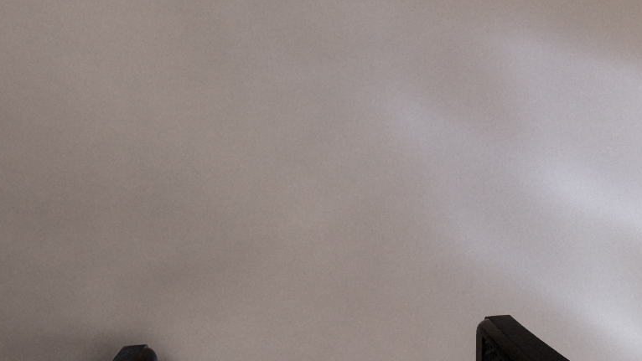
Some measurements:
closer one (the spot at (97,213), the spot at (313,356)): The spot at (97,213).
the spot at (225,258) depth (from camera): 12.2 cm.
viewer distance to the spot at (337,131): 12.5 cm.
the spot at (612,273) observed depth: 21.0 cm.
